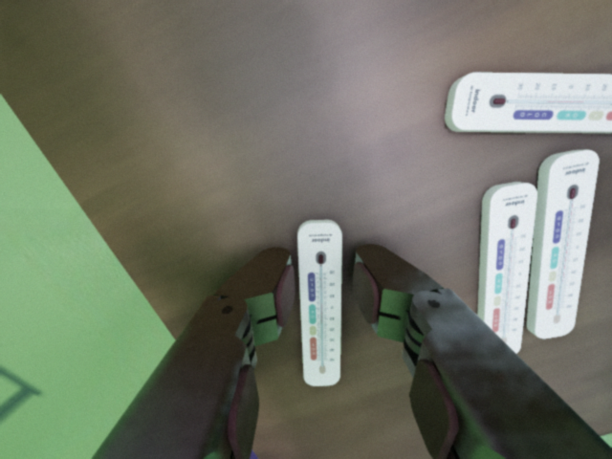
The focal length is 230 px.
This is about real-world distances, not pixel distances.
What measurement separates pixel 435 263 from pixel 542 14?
158 millimetres

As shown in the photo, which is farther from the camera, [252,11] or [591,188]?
[591,188]

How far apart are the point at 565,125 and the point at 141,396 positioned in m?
0.247

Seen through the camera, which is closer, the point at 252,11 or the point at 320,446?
the point at 252,11

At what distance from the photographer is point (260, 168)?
6.12 inches

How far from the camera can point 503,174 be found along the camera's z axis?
6.23 inches

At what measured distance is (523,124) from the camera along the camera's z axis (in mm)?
141

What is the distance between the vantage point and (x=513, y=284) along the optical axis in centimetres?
17.3

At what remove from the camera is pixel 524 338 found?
19.7cm

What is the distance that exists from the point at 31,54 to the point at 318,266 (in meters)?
0.213

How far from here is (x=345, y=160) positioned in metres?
0.155

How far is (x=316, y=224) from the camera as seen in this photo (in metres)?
0.158

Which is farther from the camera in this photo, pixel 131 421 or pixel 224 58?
pixel 224 58

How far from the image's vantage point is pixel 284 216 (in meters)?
0.165

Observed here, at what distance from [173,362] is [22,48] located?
19.7cm

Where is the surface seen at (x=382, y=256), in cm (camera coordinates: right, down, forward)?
(4.7, 1.7, 14.3)

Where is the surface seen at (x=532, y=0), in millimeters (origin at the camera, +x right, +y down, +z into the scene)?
(126, -128, 131)
